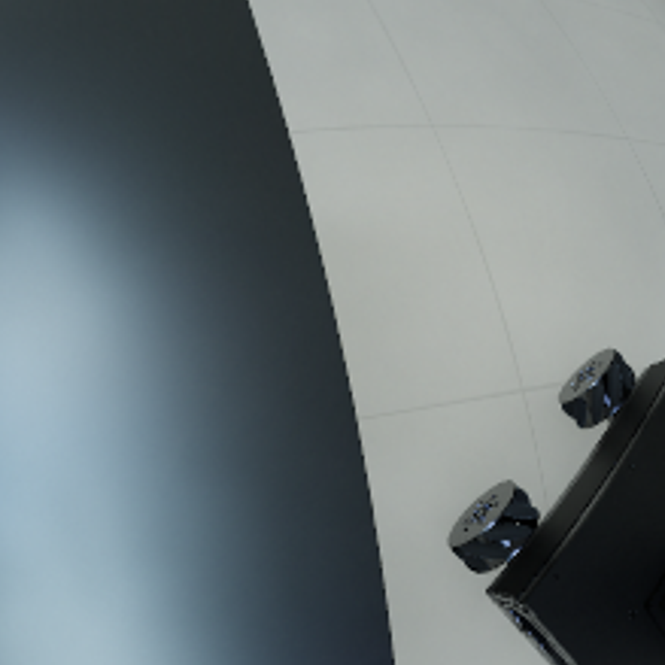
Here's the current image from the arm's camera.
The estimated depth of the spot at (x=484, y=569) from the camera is 821 millimetres.
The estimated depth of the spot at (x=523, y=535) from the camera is 804 millimetres.
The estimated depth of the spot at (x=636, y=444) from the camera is 789 millimetres.
